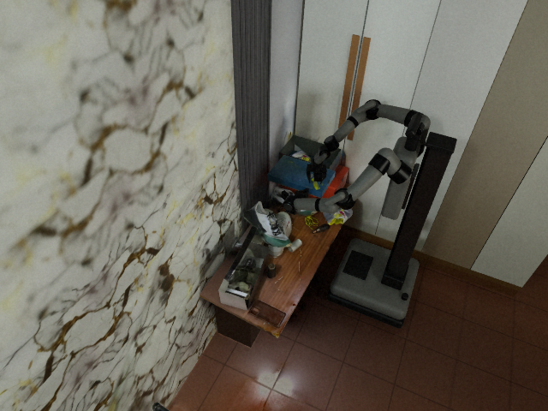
- depth of the brown phone case near (x=259, y=311)
No need to be exact.
- Approximately 2.0 m.
- Say the depth of the surface at (x=378, y=260). No need to be exact.
- 2.7 m.
- Please compute the straight-line distance between the surface at (x=378, y=260) and the brown phone case near (x=259, y=311). No need to be exact.
- approx 1.0 m
